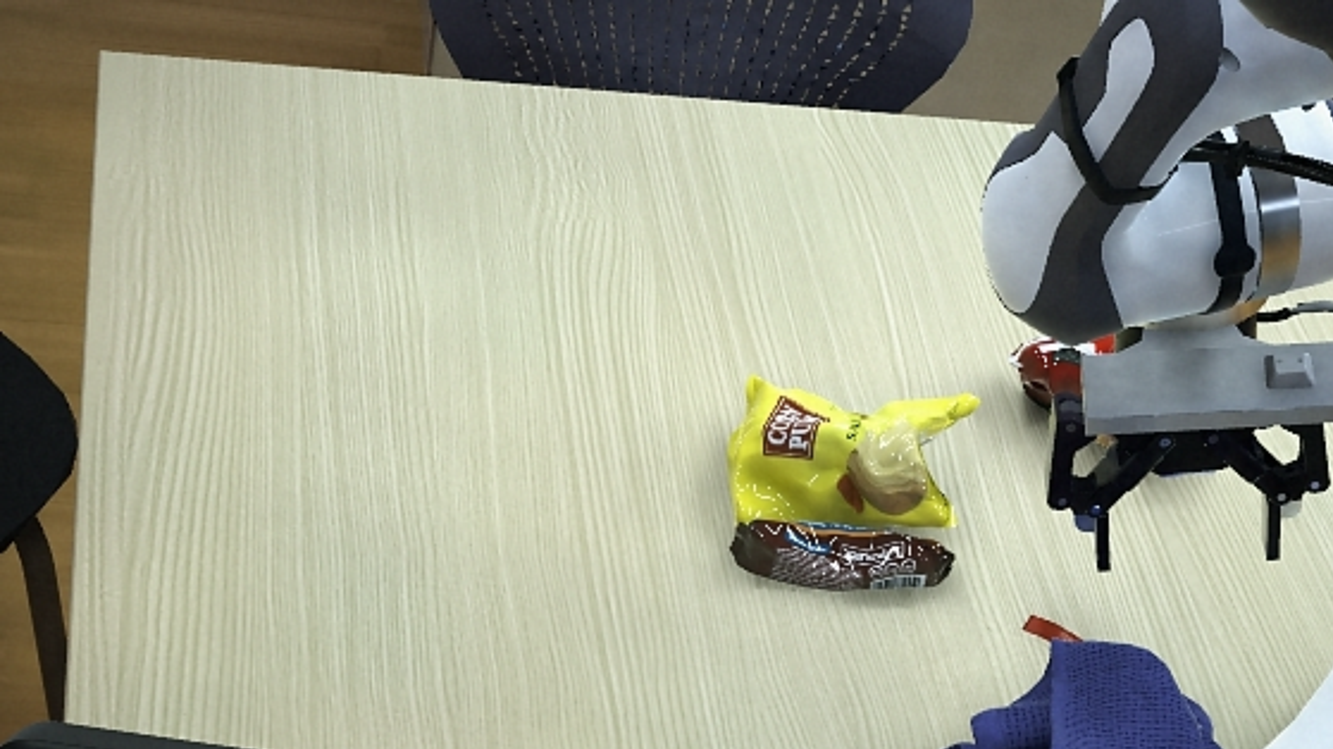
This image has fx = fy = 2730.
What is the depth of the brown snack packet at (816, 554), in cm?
160.3
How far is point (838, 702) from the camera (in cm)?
149.0
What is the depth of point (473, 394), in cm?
164.8
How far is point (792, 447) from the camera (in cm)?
157.5
